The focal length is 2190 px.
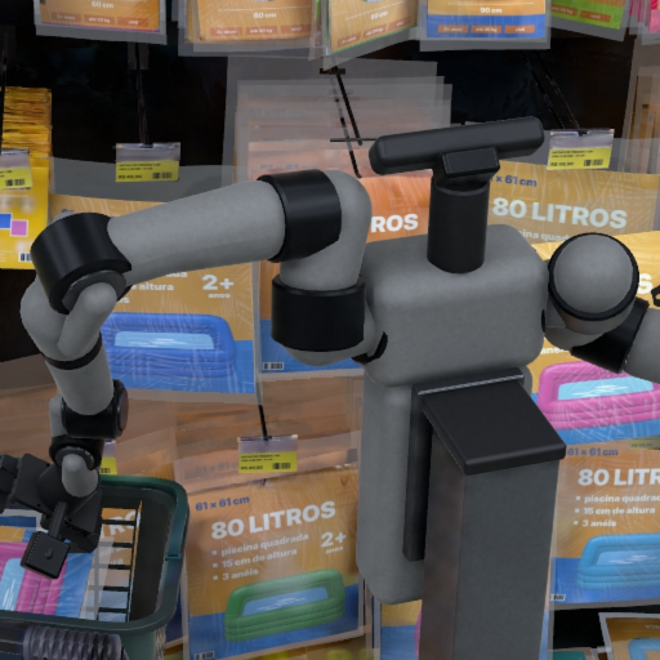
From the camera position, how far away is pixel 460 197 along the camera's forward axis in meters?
2.181

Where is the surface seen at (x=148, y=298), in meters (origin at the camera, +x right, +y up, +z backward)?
(-0.232, 0.041, -2.811)

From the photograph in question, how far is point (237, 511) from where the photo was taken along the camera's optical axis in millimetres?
3003

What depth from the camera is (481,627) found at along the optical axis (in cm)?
227.4

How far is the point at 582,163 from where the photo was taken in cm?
275.9

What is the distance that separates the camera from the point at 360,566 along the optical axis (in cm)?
244.1

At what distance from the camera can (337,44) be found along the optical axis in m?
2.642

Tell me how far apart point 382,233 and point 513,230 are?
543 mm

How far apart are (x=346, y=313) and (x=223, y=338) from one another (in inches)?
26.20

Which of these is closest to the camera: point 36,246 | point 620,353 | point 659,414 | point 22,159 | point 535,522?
point 36,246

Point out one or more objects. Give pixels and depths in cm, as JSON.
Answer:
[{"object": "price tag holder", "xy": [161, 156], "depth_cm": 268.3}]

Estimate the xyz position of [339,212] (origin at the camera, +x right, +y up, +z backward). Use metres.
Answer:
(0.009, 0.116, -2.154)

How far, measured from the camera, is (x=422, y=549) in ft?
7.719

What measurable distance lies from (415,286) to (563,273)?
154 millimetres

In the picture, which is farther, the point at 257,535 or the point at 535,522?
the point at 257,535

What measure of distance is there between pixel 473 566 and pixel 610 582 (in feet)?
3.419

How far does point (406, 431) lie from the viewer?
2.284 meters

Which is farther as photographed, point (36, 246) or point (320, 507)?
point (320, 507)
